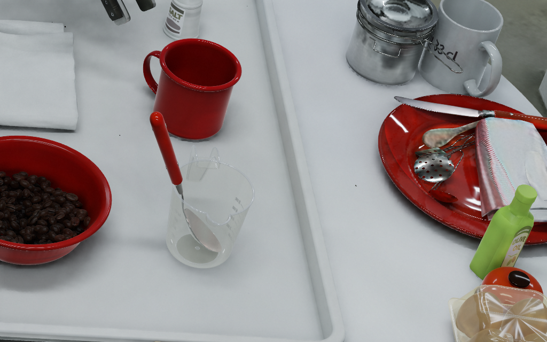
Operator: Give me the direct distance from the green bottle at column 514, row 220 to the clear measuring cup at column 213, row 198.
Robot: It comes to 1.0 ft.
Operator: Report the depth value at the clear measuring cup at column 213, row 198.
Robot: 4.6 ft or so.
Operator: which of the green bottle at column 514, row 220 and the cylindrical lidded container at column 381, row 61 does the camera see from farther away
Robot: the cylindrical lidded container
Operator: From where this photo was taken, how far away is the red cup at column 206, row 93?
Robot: That's 4.9 ft.
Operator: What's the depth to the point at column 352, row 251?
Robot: 4.8 ft.
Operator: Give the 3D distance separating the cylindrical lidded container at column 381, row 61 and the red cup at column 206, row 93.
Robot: My estimate is 0.9 ft.
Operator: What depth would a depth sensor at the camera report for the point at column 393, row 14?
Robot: Approximately 5.5 ft.
